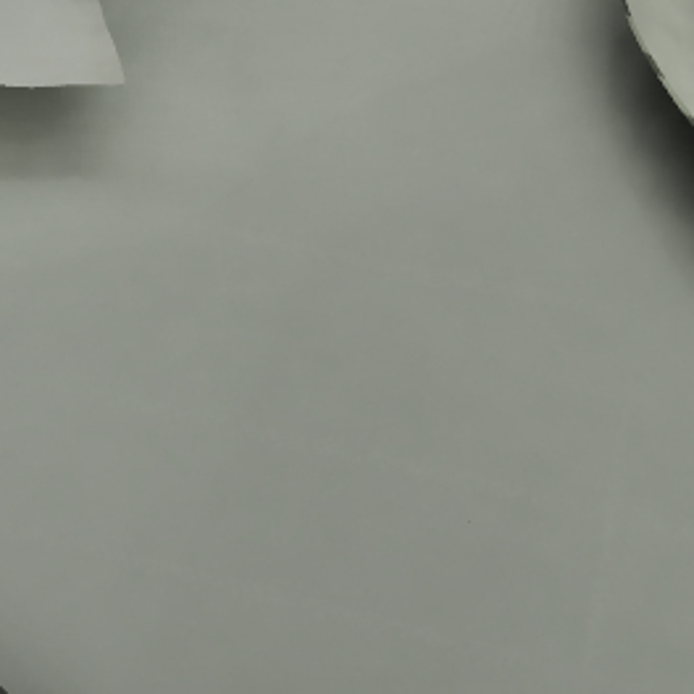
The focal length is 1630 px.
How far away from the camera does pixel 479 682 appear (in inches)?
3.64

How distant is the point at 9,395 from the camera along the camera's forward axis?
11.0cm

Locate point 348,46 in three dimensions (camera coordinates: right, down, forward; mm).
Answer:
(0, -26, 141)

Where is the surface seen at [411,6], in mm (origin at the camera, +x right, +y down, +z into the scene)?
(6, -31, 146)

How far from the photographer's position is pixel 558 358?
0.112 metres

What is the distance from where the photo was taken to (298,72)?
0.138 metres

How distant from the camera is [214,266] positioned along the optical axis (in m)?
0.120

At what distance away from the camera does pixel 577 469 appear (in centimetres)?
10.4

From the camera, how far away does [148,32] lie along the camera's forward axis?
143 mm

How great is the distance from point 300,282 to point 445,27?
37mm

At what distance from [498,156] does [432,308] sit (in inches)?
0.75

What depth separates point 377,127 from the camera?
5.20 inches

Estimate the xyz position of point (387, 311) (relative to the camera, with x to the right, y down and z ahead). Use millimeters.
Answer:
(3, -3, 115)

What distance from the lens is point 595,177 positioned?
127 mm

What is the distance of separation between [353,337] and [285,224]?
0.045 ft
